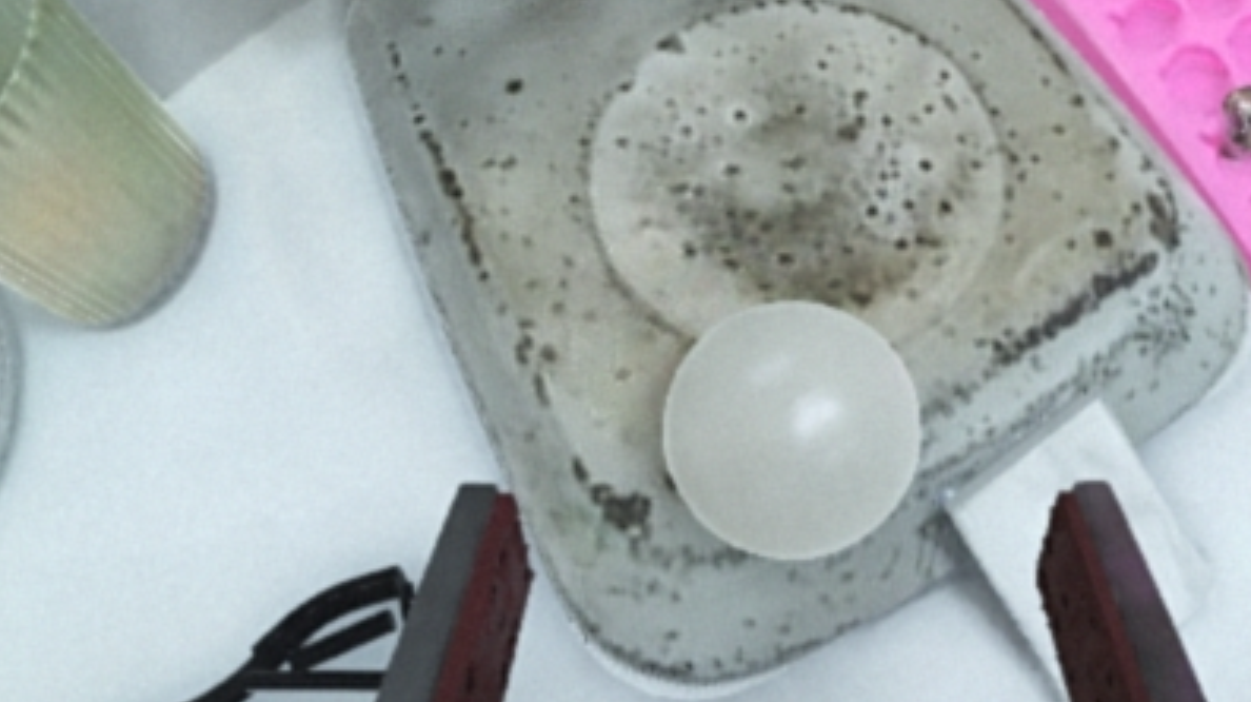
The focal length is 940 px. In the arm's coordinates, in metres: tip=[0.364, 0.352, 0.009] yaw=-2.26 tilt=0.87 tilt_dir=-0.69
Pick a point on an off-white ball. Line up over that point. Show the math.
Off-white ball: pixel (756, 453)
Where the gripper would land: (777, 571)
Gap right in the picture ≈ -0.004 m
Gap up in the picture ≈ 0.015 m
Picture right, in the arm's axes = (cos(yaw), sin(yaw)) = (cos(-2.26), sin(-2.26)) = (-0.636, -0.772)
Picture up, in the arm's axes = (-sin(yaw), cos(yaw)) = (0.772, -0.636)
Move = gap right × picture right + gap up × picture up = -0.004 × (-0.636, -0.772) + 0.015 × (0.772, -0.636) = (0.014, -0.006) m
New position = tip + move = (0.364, 0.352) + (0.014, -0.006) = (0.378, 0.346) m
Distance to move = √(0.014² + (-0.006)²) = 0.015 m
Already lined up (within 0.02 m)? 0.015 < 0.02, so yes
